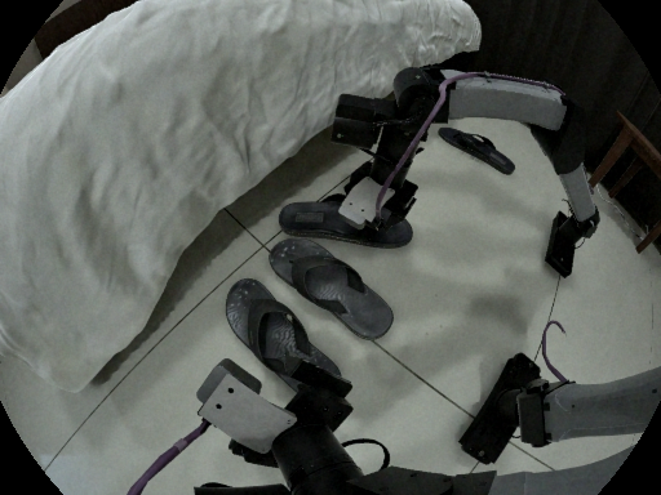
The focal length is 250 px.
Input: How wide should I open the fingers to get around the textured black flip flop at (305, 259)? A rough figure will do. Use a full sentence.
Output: To grasp the textured black flip flop at (305, 259), the gripper must open about 9 cm.
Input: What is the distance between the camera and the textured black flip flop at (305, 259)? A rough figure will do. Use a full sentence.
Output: The textured black flip flop at (305, 259) sits 44 cm from the camera.
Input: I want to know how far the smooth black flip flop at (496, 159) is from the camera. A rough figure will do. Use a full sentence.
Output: In camera coordinates, the smooth black flip flop at (496, 159) has a depth of 65 cm.
